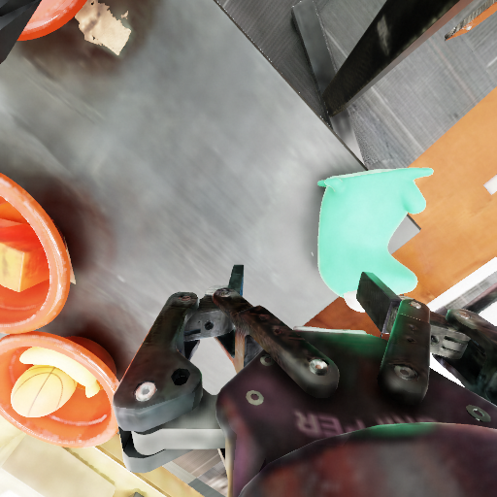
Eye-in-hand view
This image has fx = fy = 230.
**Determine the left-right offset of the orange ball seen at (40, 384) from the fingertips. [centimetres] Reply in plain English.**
The side-to-side move that centers the gripper on the orange ball seen at (40, 384) is 28.1 centimetres to the left.

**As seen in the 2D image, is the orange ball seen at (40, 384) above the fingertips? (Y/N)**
N.

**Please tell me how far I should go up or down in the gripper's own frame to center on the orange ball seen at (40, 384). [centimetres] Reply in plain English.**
For the arm to point straight at the orange ball seen at (40, 384), its up/down shift in gripper coordinates is 16.6 centimetres down.

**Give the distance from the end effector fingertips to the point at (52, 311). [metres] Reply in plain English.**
Right now, the point at (52, 311) is 0.244 metres from the gripper tips.

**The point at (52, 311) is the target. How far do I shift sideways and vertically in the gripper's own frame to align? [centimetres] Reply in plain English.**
Aligning the claw with the point at (52, 311) in gripper coordinates takes 23.4 centimetres to the left and 6.2 centimetres down.

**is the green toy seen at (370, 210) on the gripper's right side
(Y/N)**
Y

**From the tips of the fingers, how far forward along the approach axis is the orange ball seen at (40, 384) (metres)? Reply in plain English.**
Moving straight along its axis, the tool tip reaches the level of the orange ball seen at (40, 384) after 0.031 metres.

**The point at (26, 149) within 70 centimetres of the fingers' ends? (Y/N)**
Y

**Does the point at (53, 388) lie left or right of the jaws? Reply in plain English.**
Relative to the gripper, the point at (53, 388) is on the left.

